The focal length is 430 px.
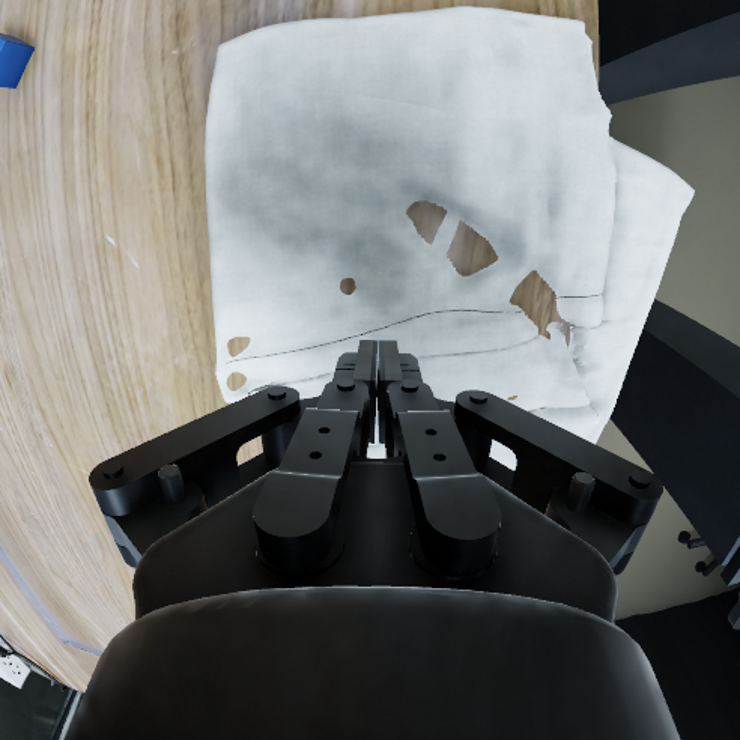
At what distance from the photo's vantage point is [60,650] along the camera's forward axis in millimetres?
382

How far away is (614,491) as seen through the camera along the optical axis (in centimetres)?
7.7

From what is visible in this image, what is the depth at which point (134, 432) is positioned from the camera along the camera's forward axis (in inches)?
8.80

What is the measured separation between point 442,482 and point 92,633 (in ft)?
1.625

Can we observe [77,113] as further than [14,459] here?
No

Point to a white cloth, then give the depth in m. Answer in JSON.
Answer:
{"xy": [346, 92], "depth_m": 0.145}

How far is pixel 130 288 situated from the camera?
188 mm

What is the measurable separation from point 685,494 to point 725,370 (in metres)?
0.135

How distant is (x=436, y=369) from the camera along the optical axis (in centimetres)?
19.2

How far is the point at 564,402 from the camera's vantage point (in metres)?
0.198

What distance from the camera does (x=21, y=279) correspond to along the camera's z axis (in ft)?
0.610

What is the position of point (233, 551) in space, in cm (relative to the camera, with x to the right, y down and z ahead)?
(-2.3, 3.0, 6.5)

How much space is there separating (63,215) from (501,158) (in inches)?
8.25

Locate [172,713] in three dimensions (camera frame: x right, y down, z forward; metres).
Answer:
(-0.014, 0.024, 0.021)

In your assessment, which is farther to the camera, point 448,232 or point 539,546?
point 448,232

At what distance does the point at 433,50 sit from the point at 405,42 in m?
0.012

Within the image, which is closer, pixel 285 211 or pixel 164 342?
pixel 285 211

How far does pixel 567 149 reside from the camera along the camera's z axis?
0.475ft
